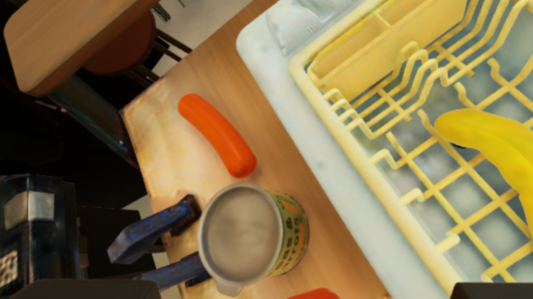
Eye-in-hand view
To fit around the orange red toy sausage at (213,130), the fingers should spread 2.6 centimeters.
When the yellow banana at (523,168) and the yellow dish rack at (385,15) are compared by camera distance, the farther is the yellow dish rack.
